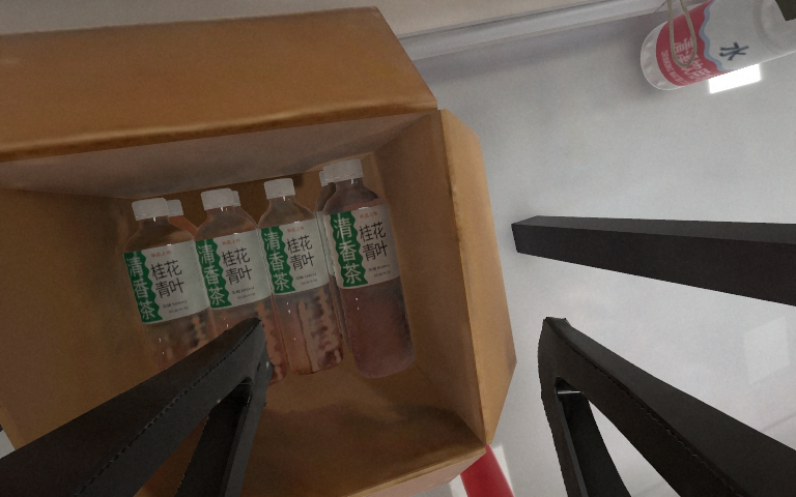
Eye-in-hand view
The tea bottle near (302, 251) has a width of 5.8 centimeters.
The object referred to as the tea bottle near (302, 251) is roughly 18.4 centimeters long.
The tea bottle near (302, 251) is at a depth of 40.6 centimeters.
